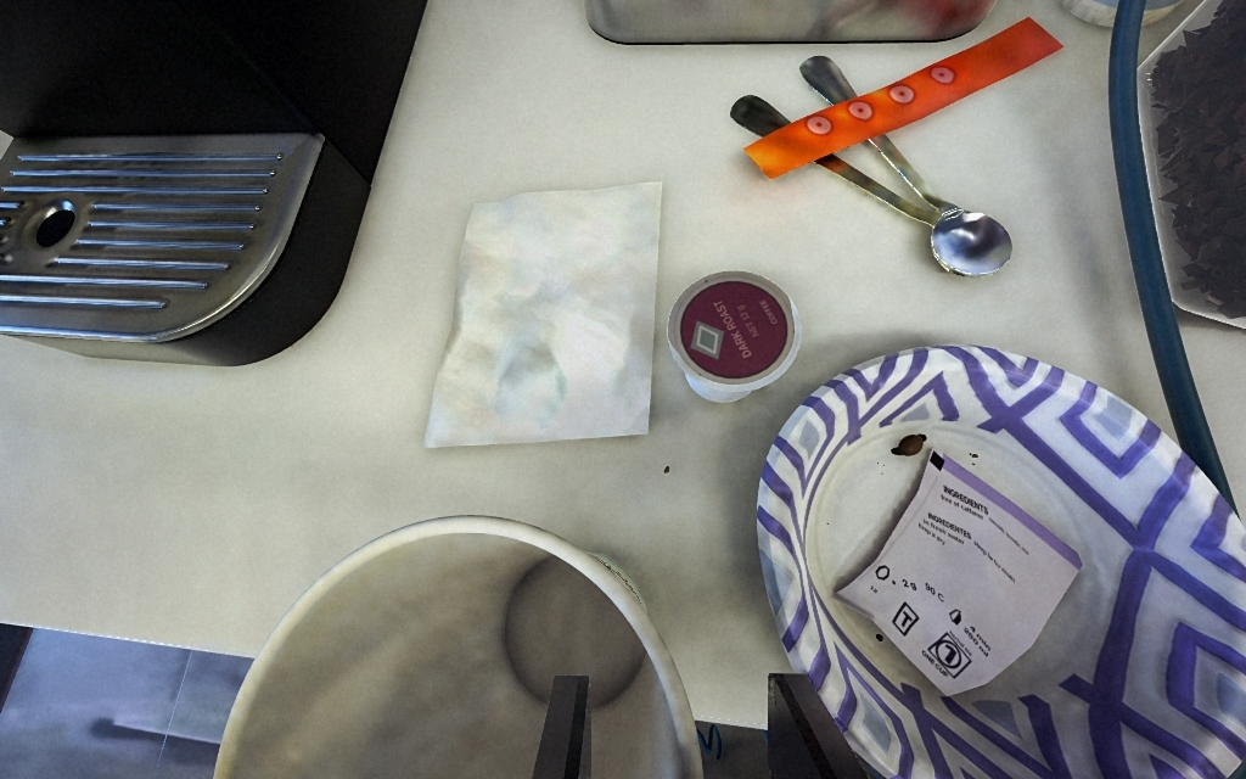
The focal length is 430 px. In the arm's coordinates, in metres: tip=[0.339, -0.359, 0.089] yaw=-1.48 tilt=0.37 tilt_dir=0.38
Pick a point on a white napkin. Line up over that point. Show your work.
White napkin: pixel (579, 354)
Where the gripper would land: (676, 611)
Error right in the picture: about -0.044 m
Error up in the picture: about 0.116 m
Picture right, in the arm's axes = (cos(yaw), sin(yaw)) = (cos(-1.48), sin(-1.48)) = (0.091, -0.996)
Picture up, in the arm's axes = (-sin(yaw), cos(yaw)) = (0.996, 0.091)
Move = error right * picture right + error up * picture up = -0.044 * (0.091, -0.996) + 0.116 * (0.996, 0.091) = (0.112, 0.054) m
Goal = tip + move = (0.339, -0.359) + (0.112, 0.054) = (0.451, -0.305) m
Length of the move = sqrt(0.112^2 + 0.054^2) = 0.124 m
Lined up before the move (within 0.02 m)? 0.124 >= 0.02, so no
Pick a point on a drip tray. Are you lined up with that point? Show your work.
Drip tray: pixel (235, 207)
Where the gripper would land: (676, 611)
Error right in the picture: about -0.209 m
Error up in the picture: about 0.185 m
Picture right, in the arm's axes = (cos(yaw), sin(yaw)) = (cos(-1.48), sin(-1.48)) = (0.091, -0.996)
Picture up, in the arm's axes = (-sin(yaw), cos(yaw)) = (0.996, 0.091)
Move = error right * picture right + error up * picture up = -0.209 * (0.091, -0.996) + 0.185 * (0.996, 0.091) = (0.165, 0.225) m
Goal = tip + move = (0.339, -0.359) + (0.165, 0.225) = (0.504, -0.134) m
Length of the move = sqrt(0.165^2 + 0.225^2) = 0.279 m
Lined up (within 0.02 m)? 0.279 >= 0.02, so no
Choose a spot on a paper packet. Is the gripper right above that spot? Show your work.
Paper packet: pixel (999, 589)
Where the gripper would land: (676, 611)
Error right in the picture: about 0.122 m
Error up in the picture: about 0.012 m
Picture right, in the arm's axes = (cos(yaw), sin(yaw)) = (cos(-1.48), sin(-1.48)) = (0.091, -0.996)
Picture up, in the arm's axes = (-sin(yaw), cos(yaw)) = (0.996, 0.091)
Move = error right * picture right + error up * picture up = 0.122 * (0.091, -0.996) + 0.012 * (0.996, 0.091) = (0.023, -0.120) m
Goal = tip + move = (0.339, -0.359) + (0.023, -0.120) = (0.362, -0.479) m
Length of the move = sqrt(0.023^2 + (-0.120)^2) = 0.122 m
Lined up (within 0.02 m)? 0.122 >= 0.02, so no
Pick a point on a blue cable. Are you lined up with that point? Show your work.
Blue cable: pixel (1156, 323)
Where the gripper would land: (676, 611)
Error right in the picture: about 0.193 m
Error up in the picture: about 0.112 m
Picture right, in the arm's axes = (cos(yaw), sin(yaw)) = (cos(-1.48), sin(-1.48)) = (0.091, -0.996)
Picture up, in the arm's axes = (-sin(yaw), cos(yaw)) = (0.996, 0.091)
Move = error right * picture right + error up * picture up = 0.193 * (0.091, -0.996) + 0.112 * (0.996, 0.091) = (0.129, -0.182) m
Goal = tip + move = (0.339, -0.359) + (0.129, -0.182) = (0.468, -0.541) m
Length of the move = sqrt(0.129^2 + (-0.182)^2) = 0.223 m
Lined up (within 0.02 m)? 0.223 >= 0.02, so no
